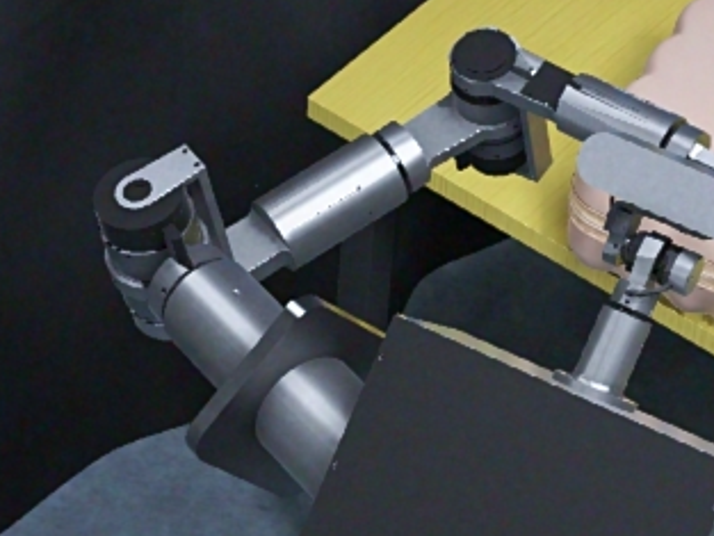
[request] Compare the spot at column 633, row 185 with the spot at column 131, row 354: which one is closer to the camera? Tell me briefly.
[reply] The closer one is the spot at column 633, row 185.
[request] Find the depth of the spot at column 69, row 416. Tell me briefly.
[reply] That's 4.26 metres.
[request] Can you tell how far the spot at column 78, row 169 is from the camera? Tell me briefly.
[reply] Roughly 4.07 metres from the viewpoint.
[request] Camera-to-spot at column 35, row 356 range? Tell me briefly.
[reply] It's about 4.16 metres away.
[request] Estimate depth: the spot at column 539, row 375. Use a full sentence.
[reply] The camera is 2.82 metres from the spot at column 539, row 375.
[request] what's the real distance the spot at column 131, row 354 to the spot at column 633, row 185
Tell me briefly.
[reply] Straight line: 1.53 metres.
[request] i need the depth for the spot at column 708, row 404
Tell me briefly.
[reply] Maybe 4.46 metres.
